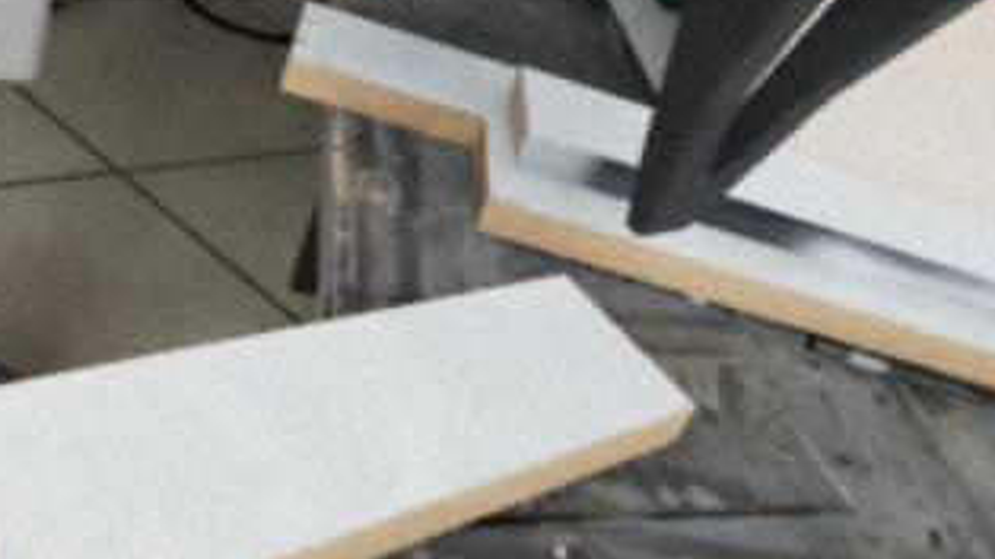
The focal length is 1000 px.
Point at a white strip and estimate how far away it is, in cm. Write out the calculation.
Position in the image: (379, 84)
Endpoints: (292, 45), (508, 111)
Span in the image = sqrt((508 - 292)^2 + (111 - 45)^2) = 226 px
Physical span: about 9.2 cm
Depth = focal length * physical span / span in the image = 1000 * 9.2 / 226 = 40.7 cm
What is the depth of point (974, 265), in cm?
40.2
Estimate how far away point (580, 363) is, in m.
0.286
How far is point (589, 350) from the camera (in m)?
0.293
